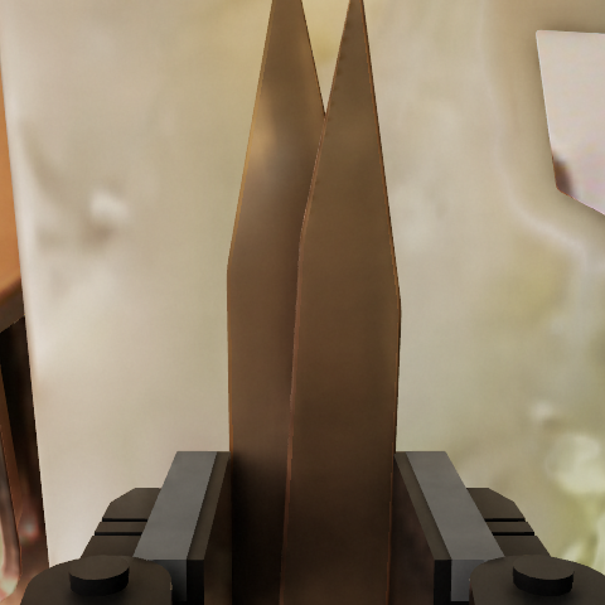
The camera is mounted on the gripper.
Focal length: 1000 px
Input: how far forward along the gripper's axis is the spot at x=96, y=366 relative to the finger tips
(A) 0.305 m
(B) 0.183 m
Output: (B) 0.183 m
Input: Is the spot at x=461, y=18 right of the gripper or left of it?
(A) left
(B) right
Output: (B) right
Input: Robot self-check: advance 0.4 m in gripper direction; still short of the spot at x=461, y=18?
(A) Yes
(B) No
Output: (B) No
Input: wrist cam says up or down from the tool axis for the spot at x=461, y=18?
(A) up
(B) down
Output: (A) up
Input: L/R offset to the spot at x=96, y=366 from the tips?
(A) 0.062 m right
(B) 0.062 m left
Output: (B) 0.062 m left
